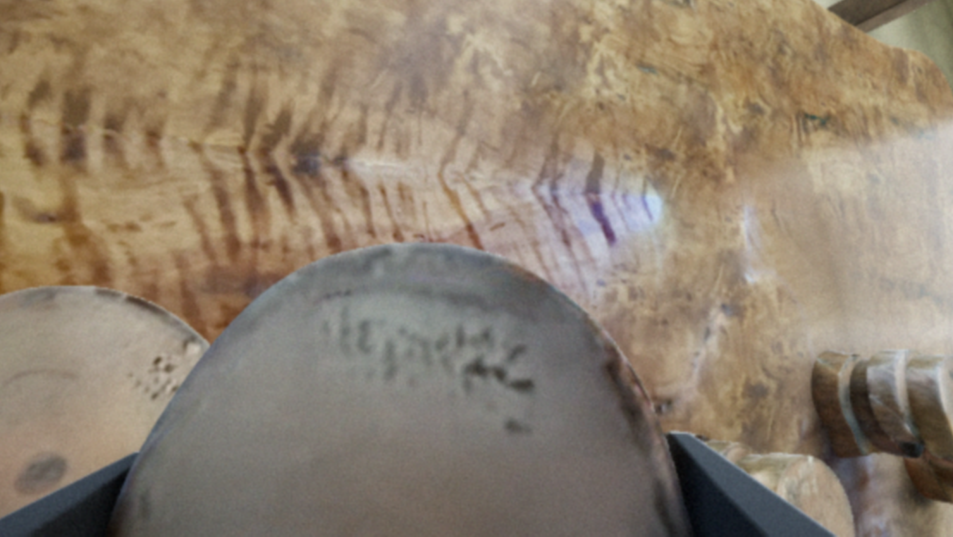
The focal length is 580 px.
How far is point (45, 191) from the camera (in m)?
0.226
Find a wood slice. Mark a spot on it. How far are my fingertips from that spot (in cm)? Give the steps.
Where the fingertips would meet: pixel (414, 479), depth: about 7.9 cm
Wood slice: pixel (897, 410), depth: about 41.6 cm
Forward = object depth - fingertip depth = 41.6 - 7.9 = 33.7 cm
Right of the fingertips: about 29.9 cm
Down from the fingertips: about 9.6 cm
Total distance = sqrt(forward^2 + right^2 + down^2) = sqrt(33.7^2 + 29.9^2 + 9.6^2) = 46.1 cm
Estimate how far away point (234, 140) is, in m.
0.270
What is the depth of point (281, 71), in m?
0.290
